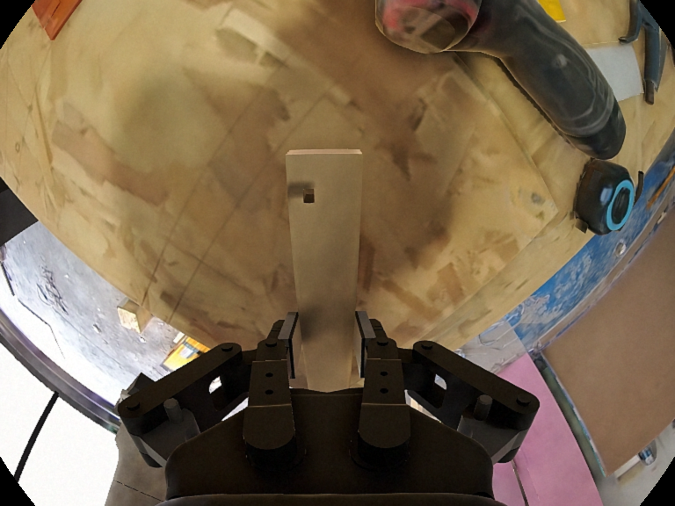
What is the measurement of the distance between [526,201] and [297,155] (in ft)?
0.595

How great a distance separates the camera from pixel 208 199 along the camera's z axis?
16.5 centimetres

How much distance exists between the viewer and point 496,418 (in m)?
0.064

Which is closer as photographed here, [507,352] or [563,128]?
[563,128]

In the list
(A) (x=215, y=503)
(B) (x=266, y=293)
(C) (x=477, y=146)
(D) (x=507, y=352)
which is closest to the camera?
(A) (x=215, y=503)

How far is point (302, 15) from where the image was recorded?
0.367ft

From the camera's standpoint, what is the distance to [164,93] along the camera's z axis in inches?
4.97

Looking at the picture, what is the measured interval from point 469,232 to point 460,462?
171mm

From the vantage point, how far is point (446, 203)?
175 mm

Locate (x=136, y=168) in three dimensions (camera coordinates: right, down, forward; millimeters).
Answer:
(-141, -60, 148)

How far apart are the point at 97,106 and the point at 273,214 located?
0.162 m

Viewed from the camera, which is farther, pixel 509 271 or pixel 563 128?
pixel 509 271

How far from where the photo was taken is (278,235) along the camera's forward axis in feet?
0.595

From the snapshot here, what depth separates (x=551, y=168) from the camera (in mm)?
171

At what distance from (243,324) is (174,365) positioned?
1568 millimetres

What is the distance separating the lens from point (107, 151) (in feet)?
0.452

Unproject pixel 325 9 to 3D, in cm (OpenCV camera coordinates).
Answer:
(-0.7, -13.9, 11.1)
